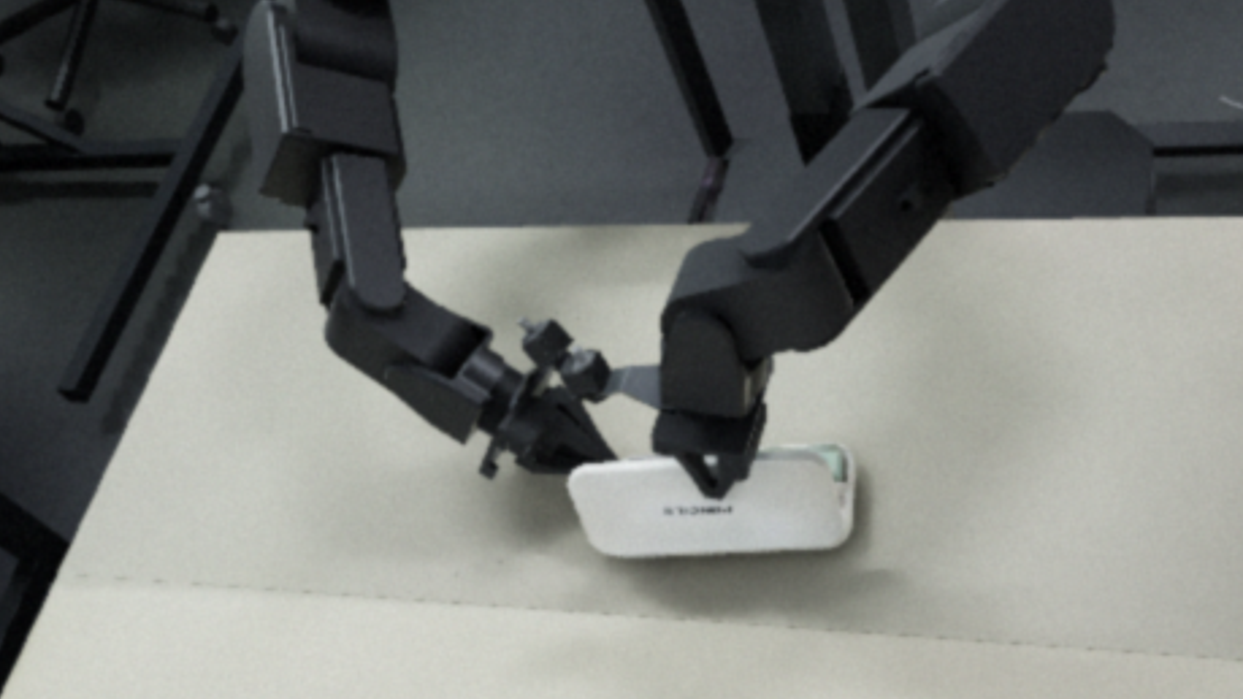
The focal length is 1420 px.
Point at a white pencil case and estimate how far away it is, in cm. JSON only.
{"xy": [621, 491], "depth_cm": 106.6}
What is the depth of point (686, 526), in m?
1.08
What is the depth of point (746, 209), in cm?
203.9
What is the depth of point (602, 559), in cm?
114.6
